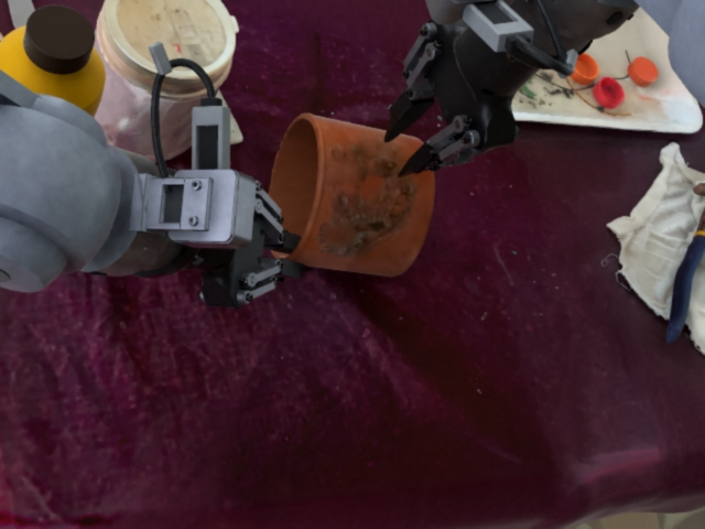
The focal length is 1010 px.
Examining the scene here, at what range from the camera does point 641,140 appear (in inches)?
41.65

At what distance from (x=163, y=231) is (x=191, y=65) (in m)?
0.097

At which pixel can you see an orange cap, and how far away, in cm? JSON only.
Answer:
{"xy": [643, 75], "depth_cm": 107.8}

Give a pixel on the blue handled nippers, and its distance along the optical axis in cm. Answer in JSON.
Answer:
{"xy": [681, 280], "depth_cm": 95.8}

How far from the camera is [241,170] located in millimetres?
845

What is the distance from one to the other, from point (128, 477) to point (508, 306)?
0.370m

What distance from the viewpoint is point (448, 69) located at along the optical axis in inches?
25.19

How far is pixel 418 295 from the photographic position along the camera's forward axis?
0.861m

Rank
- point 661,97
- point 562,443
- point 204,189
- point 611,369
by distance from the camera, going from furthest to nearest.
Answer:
1. point 661,97
2. point 611,369
3. point 562,443
4. point 204,189

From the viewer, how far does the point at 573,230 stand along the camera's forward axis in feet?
3.165

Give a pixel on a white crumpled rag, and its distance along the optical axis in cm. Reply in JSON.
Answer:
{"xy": [653, 273], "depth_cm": 96.9}

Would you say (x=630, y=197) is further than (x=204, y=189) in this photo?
Yes

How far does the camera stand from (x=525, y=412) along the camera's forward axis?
85.5 cm

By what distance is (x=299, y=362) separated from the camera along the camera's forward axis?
790 mm

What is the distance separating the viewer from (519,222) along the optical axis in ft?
3.092

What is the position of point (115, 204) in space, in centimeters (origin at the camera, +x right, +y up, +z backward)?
(-12.6, 3.2, -53.7)

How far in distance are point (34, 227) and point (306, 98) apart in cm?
44.0

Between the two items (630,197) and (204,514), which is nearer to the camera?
(204,514)

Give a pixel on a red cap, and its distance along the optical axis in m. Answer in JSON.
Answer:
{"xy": [611, 95], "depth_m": 1.061}

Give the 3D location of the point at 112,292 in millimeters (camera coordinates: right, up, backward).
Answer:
(-178, -21, -750)

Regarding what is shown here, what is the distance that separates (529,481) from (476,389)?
0.086 m
